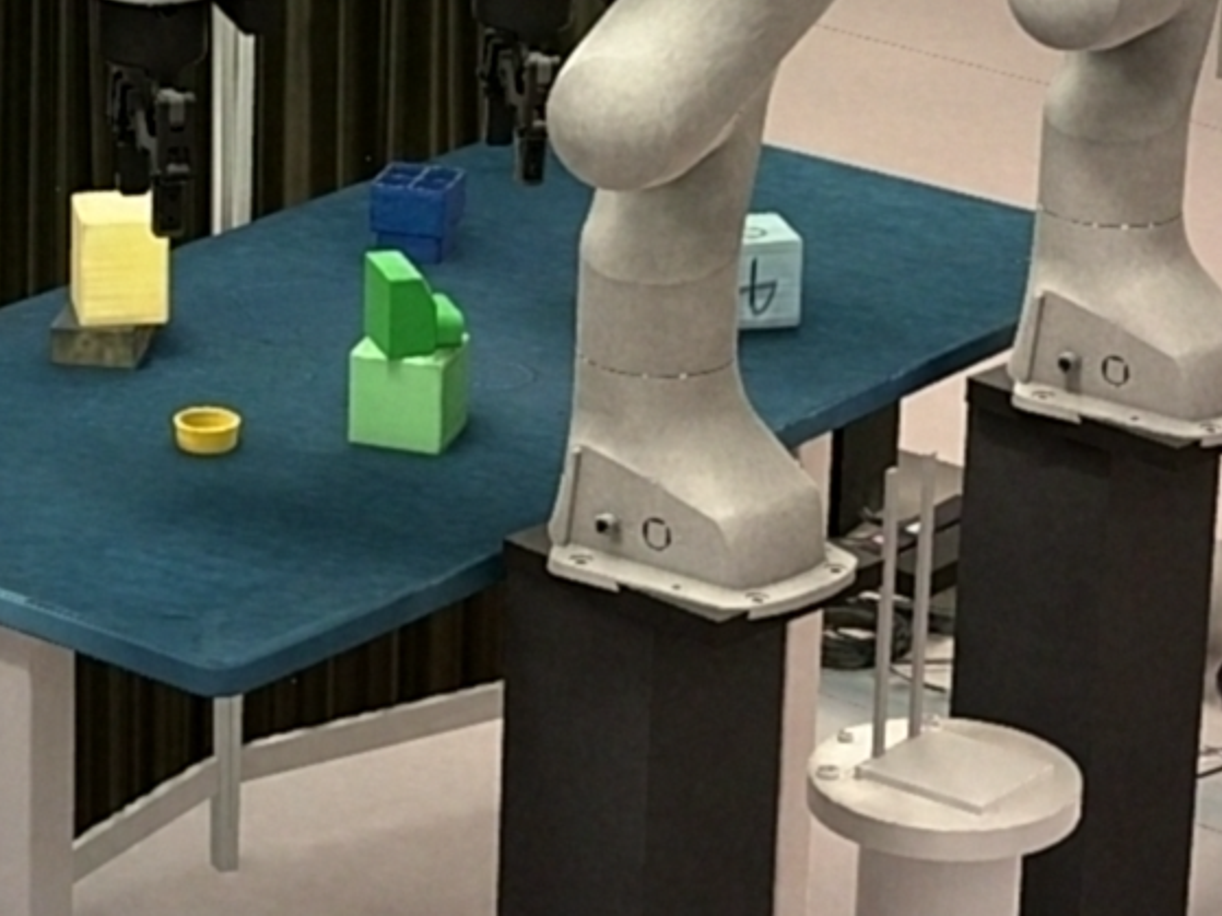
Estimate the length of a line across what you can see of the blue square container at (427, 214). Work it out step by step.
Physical size ~ 7.6 cm
Endpoints: (369, 209), (460, 218)
Size in the image = sqrt((460 - 369)**2 + (218 - 209)**2) = 91 px
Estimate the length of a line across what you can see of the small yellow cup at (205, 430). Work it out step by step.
Physical size ~ 4.2 cm
Endpoints: (177, 430), (235, 430)
Size in the image = 235 - 177 = 58 px
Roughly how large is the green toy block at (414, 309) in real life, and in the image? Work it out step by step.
Physical size ~ 6.6 cm
Endpoints: (414, 268), (414, 358)
Size in the image = 358 - 268 = 90 px
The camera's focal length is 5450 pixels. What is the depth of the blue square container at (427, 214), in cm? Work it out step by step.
Distance from the camera = focal length * physical size / size in the image = 5450 * 7.6 / 91 = 455.2 cm
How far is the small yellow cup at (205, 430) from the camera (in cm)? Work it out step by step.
Distance from the camera = focal length * physical size / size in the image = 5450 * 4.2 / 58 = 394.7 cm
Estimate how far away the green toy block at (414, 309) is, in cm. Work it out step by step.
Distance from the camera = focal length * physical size / size in the image = 5450 * 6.6 / 90 = 399.7 cm
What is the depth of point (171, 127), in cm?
367.6
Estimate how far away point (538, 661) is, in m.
3.796
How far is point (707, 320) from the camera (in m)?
3.701
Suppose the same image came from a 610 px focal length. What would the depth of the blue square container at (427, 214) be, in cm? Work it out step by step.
Distance from the camera = focal length * physical size / size in the image = 610 * 7.6 / 91 = 50.9 cm
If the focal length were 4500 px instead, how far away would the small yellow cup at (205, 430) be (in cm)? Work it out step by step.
Distance from the camera = focal length * physical size / size in the image = 4500 * 4.2 / 58 = 325.9 cm
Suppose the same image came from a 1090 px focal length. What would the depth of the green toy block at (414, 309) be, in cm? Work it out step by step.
Distance from the camera = focal length * physical size / size in the image = 1090 * 6.6 / 90 = 79.9 cm
